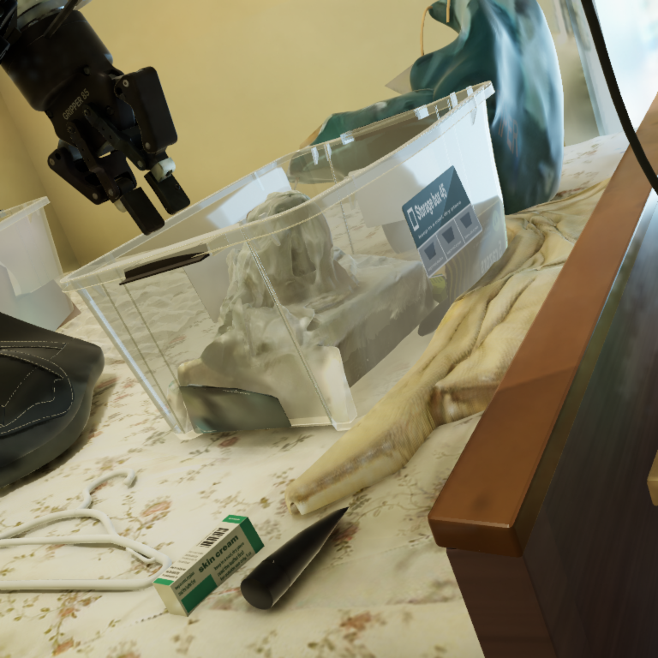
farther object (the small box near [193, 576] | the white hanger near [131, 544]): The white hanger.
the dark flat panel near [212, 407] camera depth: 108.4 cm.
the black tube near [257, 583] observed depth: 73.6 cm.
